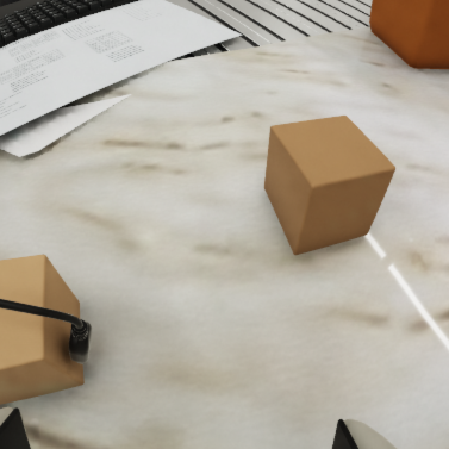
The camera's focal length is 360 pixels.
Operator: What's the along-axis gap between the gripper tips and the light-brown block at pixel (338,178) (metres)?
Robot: I'd say 0.086m.
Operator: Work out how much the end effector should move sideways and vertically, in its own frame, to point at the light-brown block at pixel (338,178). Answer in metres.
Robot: Move the gripper 0.073m to the right and 0.067m up.
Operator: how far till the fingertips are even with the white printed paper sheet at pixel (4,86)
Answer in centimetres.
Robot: 23.6cm more.
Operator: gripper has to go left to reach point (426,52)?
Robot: No.
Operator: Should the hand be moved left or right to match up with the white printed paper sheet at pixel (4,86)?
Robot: Left, I think.
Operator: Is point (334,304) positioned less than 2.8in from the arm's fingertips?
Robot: No.
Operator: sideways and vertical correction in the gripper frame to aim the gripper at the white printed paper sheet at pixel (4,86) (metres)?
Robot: Go 0.199m to the left and 0.158m up.
